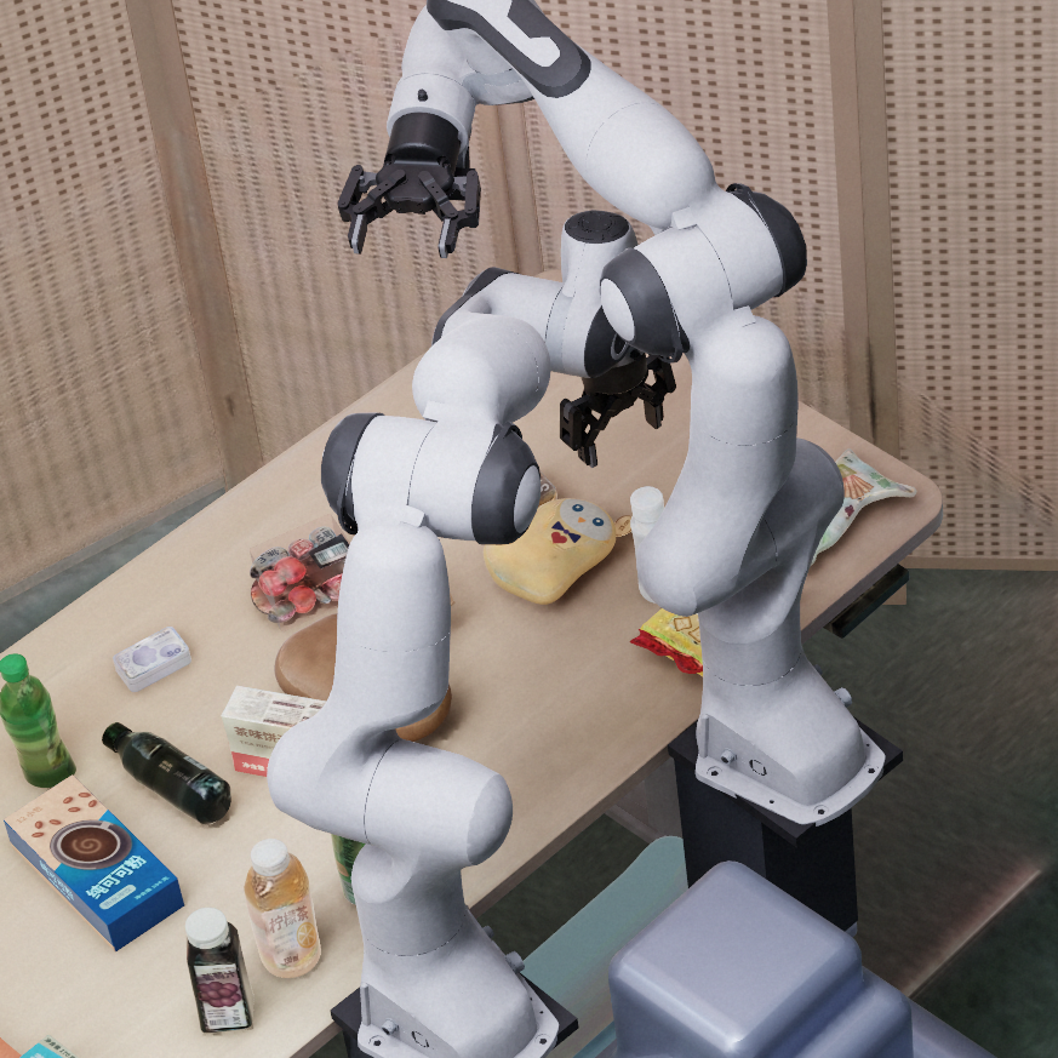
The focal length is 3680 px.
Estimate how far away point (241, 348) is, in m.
5.29
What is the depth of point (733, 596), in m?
3.97
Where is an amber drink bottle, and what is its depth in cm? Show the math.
Position in the image: (287, 896)
Opposite edges: (251, 922), (313, 910)
Size in pixels = √((313 - 251)² + (922 - 910)²) = 63 px
True size ≈ 6.7 cm
Distance from the camera = focal length × true size / size in pixels = 3680 × 6.7 / 63 = 391.4 cm
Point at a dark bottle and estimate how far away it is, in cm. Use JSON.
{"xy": [202, 784], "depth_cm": 407.2}
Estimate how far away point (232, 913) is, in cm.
401.4
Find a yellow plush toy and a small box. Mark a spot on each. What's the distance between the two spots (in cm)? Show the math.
Yellow plush toy: pixel (525, 564), depth ≈ 428.5 cm
Small box: pixel (142, 661), depth ≈ 425.9 cm
Gap in the image plane ≈ 45.6 cm
Depth gap = 428.5 - 425.9 = 2.6 cm
Straight-line distance = √(gap in the image plane² + depth gap²) = √(45.6² + 2.6²) = 45.7 cm
